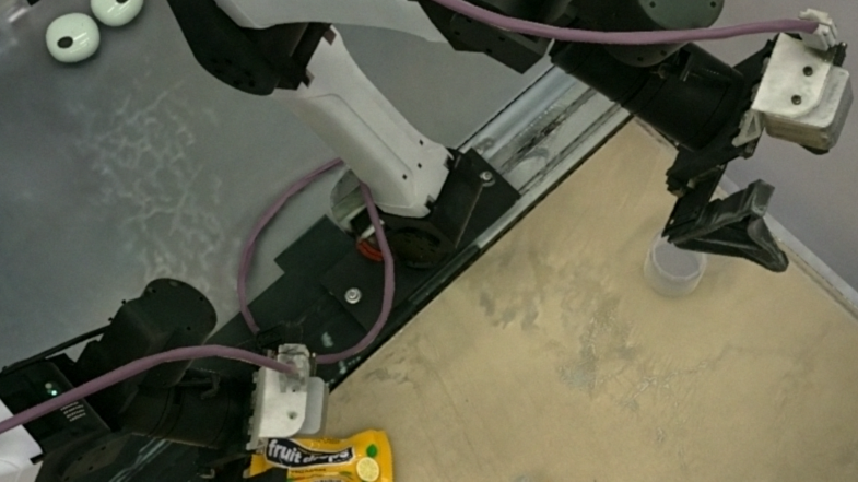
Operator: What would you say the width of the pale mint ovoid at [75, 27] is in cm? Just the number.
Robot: 5
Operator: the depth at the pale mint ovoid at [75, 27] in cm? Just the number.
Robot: 129
